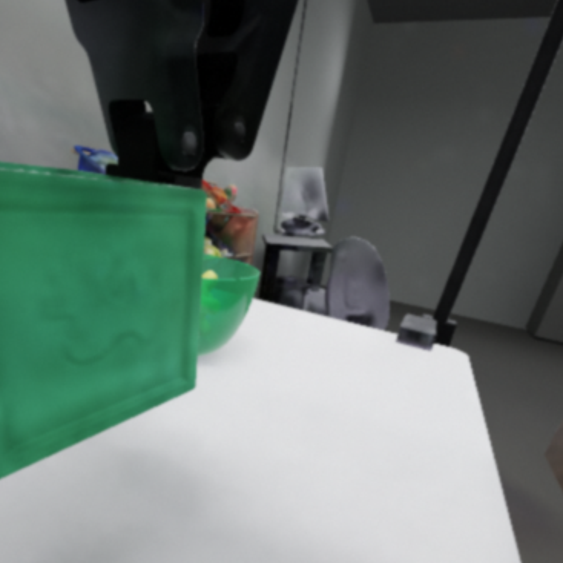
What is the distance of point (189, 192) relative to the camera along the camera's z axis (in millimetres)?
86

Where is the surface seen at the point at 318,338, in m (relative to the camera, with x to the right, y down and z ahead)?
(0.043, 0.078, 0.456)

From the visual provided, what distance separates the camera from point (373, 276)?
1.51m

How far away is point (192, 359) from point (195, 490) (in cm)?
11.2

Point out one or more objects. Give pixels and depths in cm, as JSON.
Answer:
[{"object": "green block", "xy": [72, 299], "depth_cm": 6.7}]

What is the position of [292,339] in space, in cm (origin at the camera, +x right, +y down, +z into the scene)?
(1.1, 7.6, 43.4)

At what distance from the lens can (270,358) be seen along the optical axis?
364 mm

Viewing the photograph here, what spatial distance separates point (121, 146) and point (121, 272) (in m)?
0.04

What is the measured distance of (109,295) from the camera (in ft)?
0.24

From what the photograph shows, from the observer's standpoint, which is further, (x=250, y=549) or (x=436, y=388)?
(x=436, y=388)

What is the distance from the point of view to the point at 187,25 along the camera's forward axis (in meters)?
0.09

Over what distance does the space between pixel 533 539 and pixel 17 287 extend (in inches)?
63.77

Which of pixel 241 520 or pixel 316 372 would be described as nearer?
pixel 241 520

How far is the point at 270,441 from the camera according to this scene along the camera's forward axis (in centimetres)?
22.2

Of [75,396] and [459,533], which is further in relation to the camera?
[459,533]

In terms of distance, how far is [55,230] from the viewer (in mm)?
63

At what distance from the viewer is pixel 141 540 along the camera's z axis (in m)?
0.13

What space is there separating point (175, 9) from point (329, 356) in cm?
35.0
